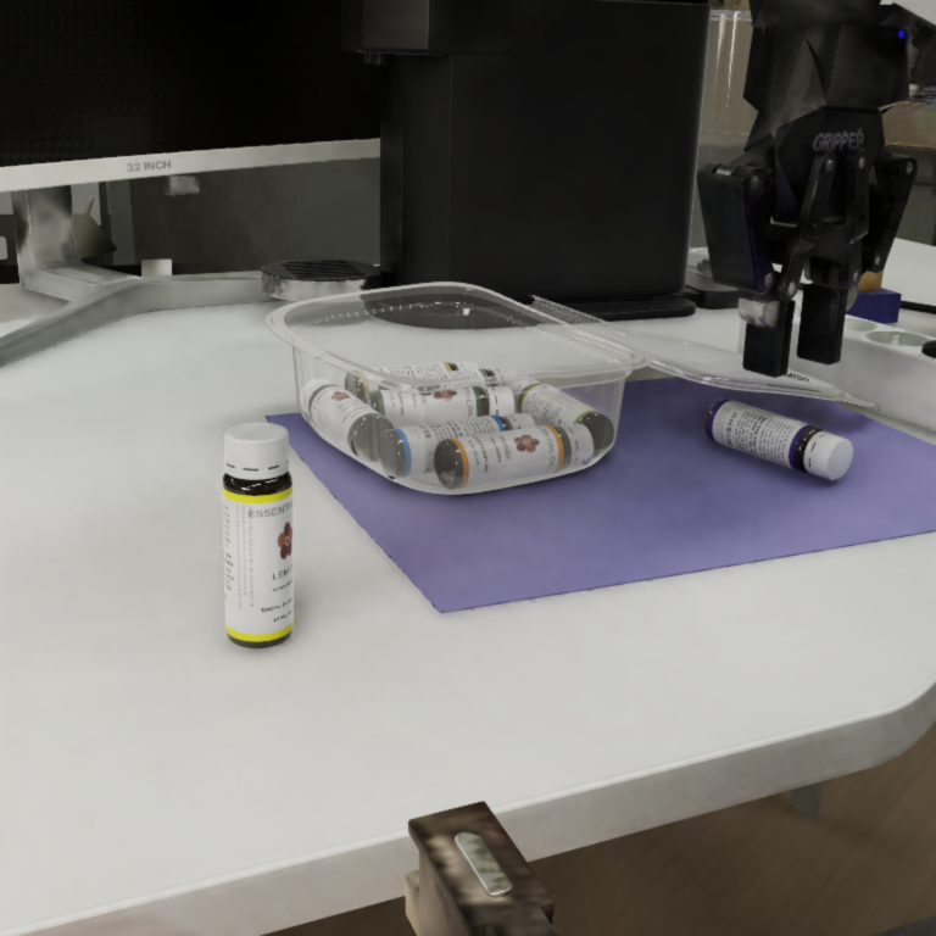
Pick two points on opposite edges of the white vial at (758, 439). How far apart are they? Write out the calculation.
Actual size ≈ 2.4 cm
Edges: (754, 455), (768, 412)
Size in the image = √((768 − 754)² + (455 − 412)²) = 45 px
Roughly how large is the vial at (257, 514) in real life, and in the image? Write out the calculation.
Actual size ≈ 7.9 cm
Edges: (256, 423), (259, 648)
Size in the image = √((259 − 256)² + (648 − 423)²) = 225 px
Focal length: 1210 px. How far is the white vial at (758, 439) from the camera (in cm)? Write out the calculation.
Depth = focal length × actual size / size in the image = 1210 × 2.4 / 45 = 64.5 cm
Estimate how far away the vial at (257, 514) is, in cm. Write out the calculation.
Depth = focal length × actual size / size in the image = 1210 × 7.9 / 225 = 42.5 cm
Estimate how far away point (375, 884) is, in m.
0.333
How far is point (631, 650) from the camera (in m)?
0.434
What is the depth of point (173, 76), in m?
0.865
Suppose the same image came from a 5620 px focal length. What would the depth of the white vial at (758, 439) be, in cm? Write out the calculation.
Depth = focal length × actual size / size in the image = 5620 × 2.4 / 45 = 299.7 cm
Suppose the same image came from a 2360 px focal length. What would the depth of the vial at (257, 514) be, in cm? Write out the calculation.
Depth = focal length × actual size / size in the image = 2360 × 7.9 / 225 = 82.9 cm
